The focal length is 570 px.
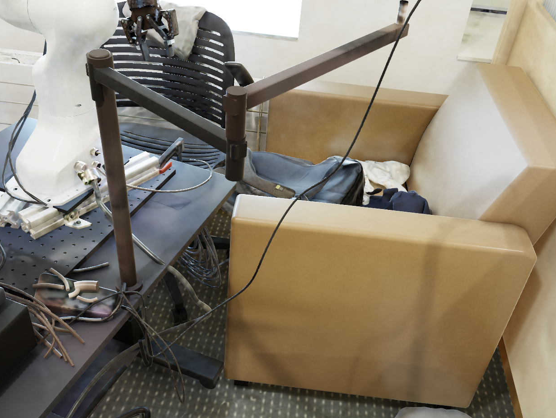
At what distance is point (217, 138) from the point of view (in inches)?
25.18

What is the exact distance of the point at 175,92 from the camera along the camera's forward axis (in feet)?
6.140

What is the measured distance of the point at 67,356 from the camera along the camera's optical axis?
0.876m

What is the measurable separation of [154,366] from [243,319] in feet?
1.362

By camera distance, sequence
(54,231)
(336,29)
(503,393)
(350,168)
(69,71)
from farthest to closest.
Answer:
(336,29), (503,393), (350,168), (54,231), (69,71)

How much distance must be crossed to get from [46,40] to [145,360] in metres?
0.593

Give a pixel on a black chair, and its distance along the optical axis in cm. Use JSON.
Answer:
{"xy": [208, 22], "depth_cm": 174.3}

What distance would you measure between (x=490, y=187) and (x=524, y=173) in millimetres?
96

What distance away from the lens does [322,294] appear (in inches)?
54.19

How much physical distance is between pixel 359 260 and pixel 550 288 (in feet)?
1.492

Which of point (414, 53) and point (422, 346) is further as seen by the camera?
point (414, 53)

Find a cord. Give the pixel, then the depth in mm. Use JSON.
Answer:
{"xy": [142, 322], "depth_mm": 973}

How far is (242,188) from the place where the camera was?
166.0cm

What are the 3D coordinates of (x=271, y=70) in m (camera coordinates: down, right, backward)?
(-0.489, -0.024, -2.024)

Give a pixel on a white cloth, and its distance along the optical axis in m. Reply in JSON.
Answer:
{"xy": [400, 171], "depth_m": 1.861}

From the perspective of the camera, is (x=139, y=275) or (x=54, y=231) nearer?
(x=139, y=275)

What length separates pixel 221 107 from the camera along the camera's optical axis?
5.907 ft

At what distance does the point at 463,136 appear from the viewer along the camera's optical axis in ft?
5.002

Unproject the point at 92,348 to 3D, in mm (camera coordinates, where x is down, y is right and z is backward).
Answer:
(220, -293, -907)

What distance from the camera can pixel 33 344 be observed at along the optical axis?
0.877m
